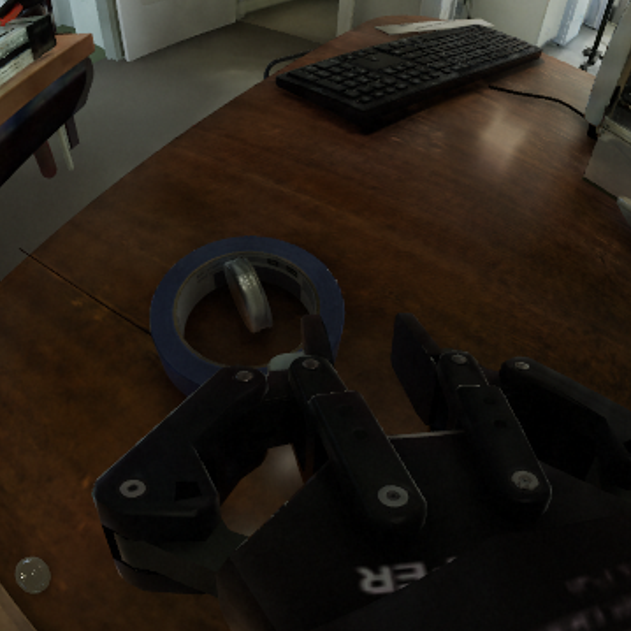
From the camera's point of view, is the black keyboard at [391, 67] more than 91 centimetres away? Nope.
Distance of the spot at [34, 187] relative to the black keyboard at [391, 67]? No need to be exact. 159 centimetres.
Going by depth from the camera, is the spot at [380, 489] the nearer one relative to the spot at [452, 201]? Yep.
